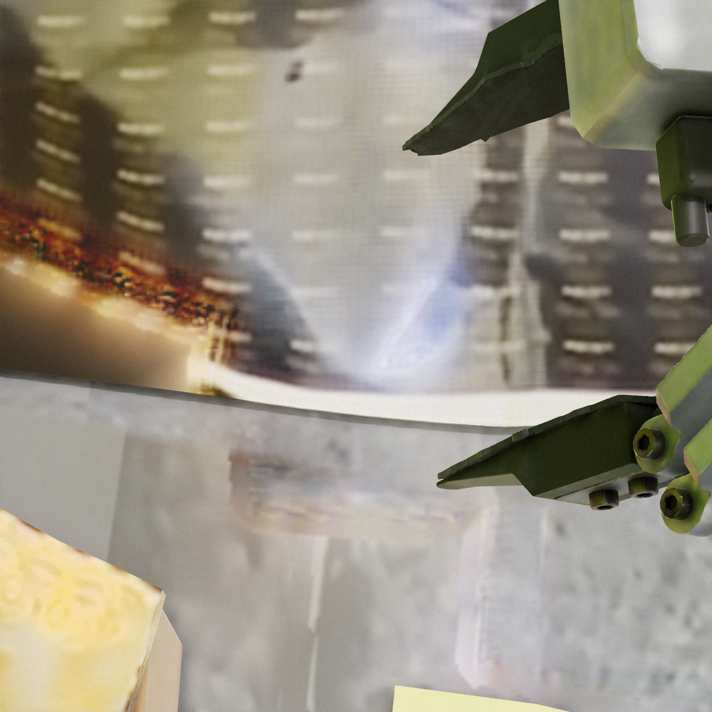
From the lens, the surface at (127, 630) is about 0.537 m away.
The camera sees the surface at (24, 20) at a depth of 0.691 m.
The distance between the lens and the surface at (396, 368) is 0.650 m.
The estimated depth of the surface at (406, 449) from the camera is 0.645 m.
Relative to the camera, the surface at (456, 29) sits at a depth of 0.687 m.
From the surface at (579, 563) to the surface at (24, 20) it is 0.260 m.
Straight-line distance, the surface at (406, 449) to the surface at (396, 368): 0.026 m.
